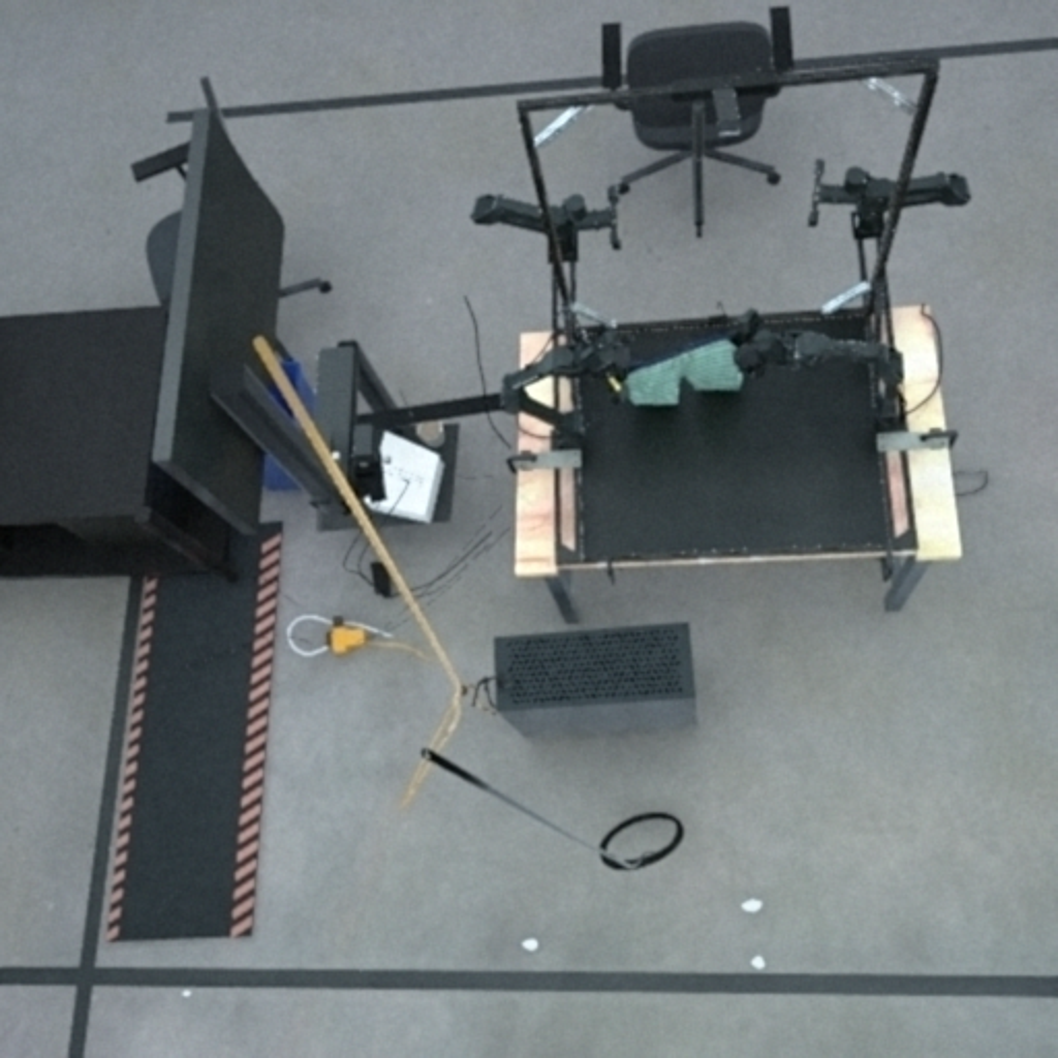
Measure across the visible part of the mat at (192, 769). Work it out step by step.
Real size: about 130.1 cm
Edges: (179, 940), (207, 574)
Apparent size = sqrt((207 - 179)^2 + (940 - 574)^2) = 367 px
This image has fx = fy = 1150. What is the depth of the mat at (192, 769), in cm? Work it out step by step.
Distance from the camera = focal length * real size / apparent size = 1150 * 130.1 / 367 = 407.7 cm
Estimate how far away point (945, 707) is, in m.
3.84
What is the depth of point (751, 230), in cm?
450.0
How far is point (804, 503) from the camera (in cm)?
327.1
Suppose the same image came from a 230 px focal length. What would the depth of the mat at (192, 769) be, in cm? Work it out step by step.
Distance from the camera = focal length * real size / apparent size = 230 * 130.1 / 367 = 81.5 cm
